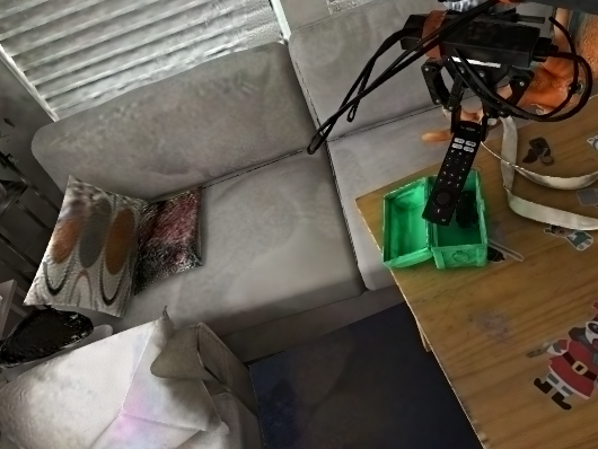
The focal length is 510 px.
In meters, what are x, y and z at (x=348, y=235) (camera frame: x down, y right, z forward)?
(0.032, 0.150, 1.546)

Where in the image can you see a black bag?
[51, 339]

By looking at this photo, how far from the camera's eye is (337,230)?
1.55 meters

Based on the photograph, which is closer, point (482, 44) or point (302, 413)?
point (482, 44)

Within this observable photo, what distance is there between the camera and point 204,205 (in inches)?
70.58

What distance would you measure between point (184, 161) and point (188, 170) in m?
0.04

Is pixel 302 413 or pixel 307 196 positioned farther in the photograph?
pixel 307 196

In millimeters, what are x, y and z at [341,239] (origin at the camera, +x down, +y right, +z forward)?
(45, 128, 1525)

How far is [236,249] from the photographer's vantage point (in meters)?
1.62

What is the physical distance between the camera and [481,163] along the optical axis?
2.799 feet

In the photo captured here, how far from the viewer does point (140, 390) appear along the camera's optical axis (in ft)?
4.35

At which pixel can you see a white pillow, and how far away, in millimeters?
[66,408], 1319 millimeters

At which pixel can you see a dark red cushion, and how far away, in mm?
[177,241], 1652 mm

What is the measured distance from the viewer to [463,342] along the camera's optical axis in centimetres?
67.0

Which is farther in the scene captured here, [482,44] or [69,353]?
[69,353]

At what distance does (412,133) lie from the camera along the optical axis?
1.70 meters

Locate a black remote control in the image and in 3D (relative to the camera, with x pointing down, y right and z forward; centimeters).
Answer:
(457,167), at (-7.6, 21.2, 67.5)

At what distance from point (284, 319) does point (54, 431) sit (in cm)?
67.1

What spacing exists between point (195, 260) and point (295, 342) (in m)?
0.43

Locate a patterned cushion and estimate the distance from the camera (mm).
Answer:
(86, 246), 1605 mm

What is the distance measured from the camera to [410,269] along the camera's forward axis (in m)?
0.77

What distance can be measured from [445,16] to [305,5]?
1.25 metres
